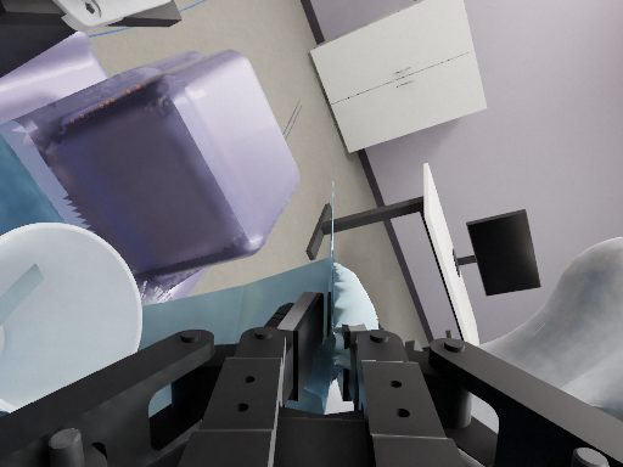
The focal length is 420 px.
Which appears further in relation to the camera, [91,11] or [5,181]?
[91,11]

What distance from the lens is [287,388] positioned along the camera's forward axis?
0.378 ft

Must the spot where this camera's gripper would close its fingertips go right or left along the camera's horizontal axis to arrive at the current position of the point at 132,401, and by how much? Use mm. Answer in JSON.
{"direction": "left", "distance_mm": 42}

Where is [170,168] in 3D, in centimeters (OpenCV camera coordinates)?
(-13.9, -6.4, 40.9)

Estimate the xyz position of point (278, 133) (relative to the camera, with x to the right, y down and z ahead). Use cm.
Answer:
(-4.4, -13.3, 55.2)

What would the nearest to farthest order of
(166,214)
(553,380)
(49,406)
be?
(49,406)
(553,380)
(166,214)

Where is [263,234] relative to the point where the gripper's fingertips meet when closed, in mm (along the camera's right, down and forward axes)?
(-57, -32, 307)

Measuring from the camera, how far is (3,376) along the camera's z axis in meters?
0.21

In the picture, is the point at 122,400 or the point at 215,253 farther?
the point at 215,253

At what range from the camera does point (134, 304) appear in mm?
196

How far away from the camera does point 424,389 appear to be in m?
0.08

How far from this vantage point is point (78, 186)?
44.7 cm

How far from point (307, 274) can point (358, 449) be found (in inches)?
4.98

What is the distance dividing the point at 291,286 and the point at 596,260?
0.25m

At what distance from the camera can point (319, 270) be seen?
0.631 ft

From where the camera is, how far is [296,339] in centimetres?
11.8

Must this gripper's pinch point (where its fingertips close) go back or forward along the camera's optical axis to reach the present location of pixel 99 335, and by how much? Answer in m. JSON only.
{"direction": "forward", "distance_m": 0.050}

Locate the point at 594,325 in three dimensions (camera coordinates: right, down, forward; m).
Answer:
(0.203, 0.066, 0.298)

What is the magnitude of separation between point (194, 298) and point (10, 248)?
8.8 cm

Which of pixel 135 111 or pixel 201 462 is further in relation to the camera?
pixel 135 111

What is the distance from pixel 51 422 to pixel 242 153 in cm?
39.7

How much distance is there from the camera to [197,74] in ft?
1.36

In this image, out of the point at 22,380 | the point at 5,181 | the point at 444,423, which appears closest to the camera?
the point at 444,423

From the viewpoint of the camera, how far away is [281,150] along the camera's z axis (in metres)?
0.55

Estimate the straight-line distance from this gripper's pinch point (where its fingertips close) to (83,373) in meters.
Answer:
0.12

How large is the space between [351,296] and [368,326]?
0.41 inches

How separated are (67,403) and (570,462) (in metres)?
0.10
